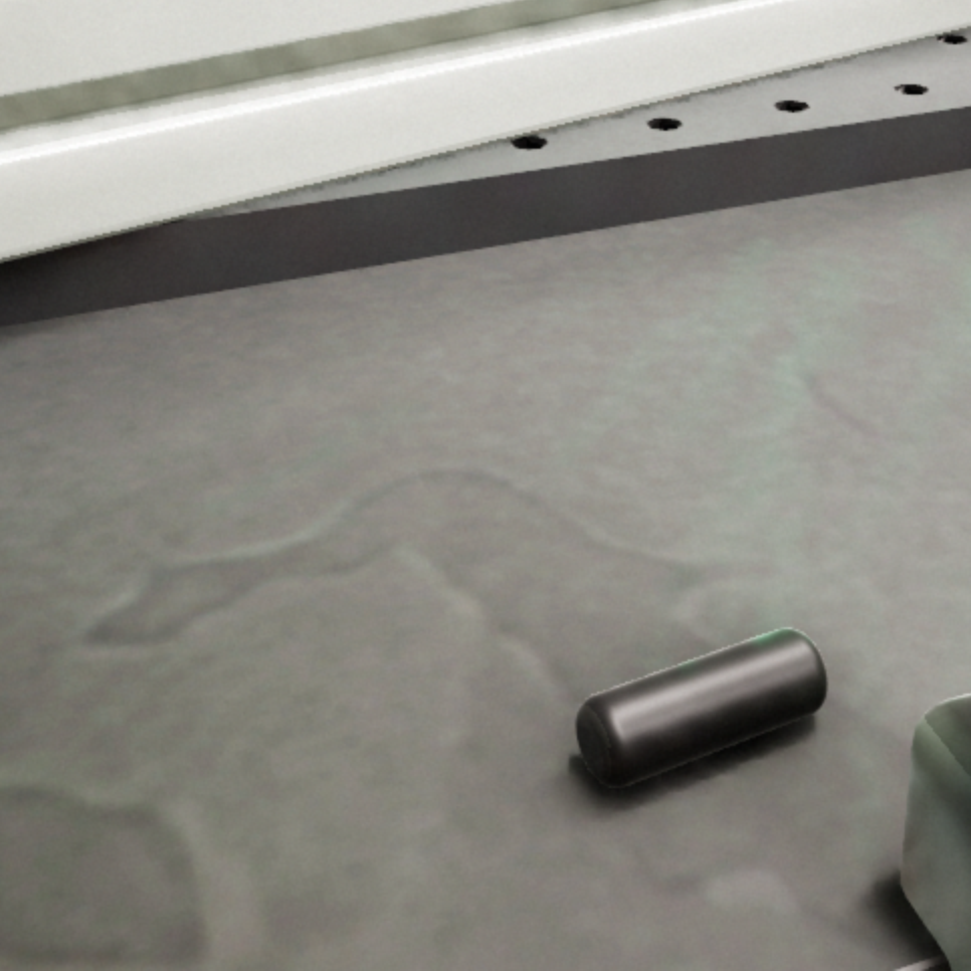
Question: Estimate the actual length of the black cylinder. I need it in inches. Digits only.
Answer: 1.0

Question: What depth would a depth sensor at the camera report for the black cylinder? I need it in inches. Digits only.
Answer: 5.7

